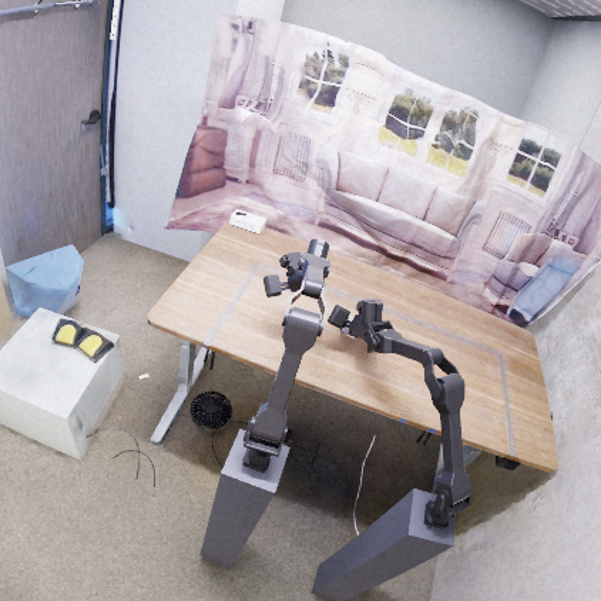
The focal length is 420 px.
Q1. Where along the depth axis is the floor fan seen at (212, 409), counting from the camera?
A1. Looks like 6.4 ft.

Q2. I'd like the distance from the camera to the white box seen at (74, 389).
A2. It's roughly 5.0 ft from the lens.

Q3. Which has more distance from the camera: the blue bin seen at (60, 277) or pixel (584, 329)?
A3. It's the blue bin seen at (60, 277).

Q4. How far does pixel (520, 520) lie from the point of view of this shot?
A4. It's roughly 4.2 ft from the lens.

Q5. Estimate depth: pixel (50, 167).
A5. Close to 6.7 ft.

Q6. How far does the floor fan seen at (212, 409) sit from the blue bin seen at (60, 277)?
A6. The distance is about 3.3 ft.

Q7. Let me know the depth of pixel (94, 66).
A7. Roughly 6.6 ft from the viewpoint.

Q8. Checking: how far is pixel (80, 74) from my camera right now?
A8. Its depth is about 6.4 ft.

